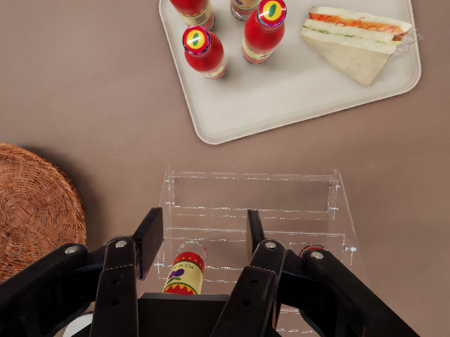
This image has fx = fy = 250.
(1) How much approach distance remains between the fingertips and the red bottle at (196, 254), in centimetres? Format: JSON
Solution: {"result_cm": 19.3}
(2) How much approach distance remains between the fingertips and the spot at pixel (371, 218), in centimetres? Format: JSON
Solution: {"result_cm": 29.2}
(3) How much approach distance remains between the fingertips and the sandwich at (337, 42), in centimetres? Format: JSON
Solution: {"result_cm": 22.8}
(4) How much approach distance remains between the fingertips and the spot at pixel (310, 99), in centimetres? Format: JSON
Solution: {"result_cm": 29.1}
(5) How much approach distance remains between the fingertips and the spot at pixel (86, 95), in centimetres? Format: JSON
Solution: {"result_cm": 31.0}
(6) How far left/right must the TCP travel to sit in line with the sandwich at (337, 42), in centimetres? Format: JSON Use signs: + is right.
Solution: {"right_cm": 17.0}
